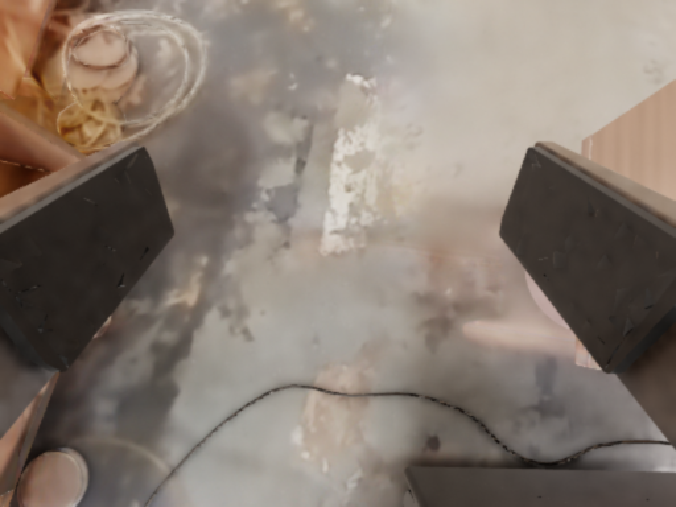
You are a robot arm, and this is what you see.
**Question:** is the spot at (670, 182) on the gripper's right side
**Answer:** Yep.

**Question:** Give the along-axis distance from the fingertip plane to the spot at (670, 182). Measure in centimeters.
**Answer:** 24.9 centimeters.

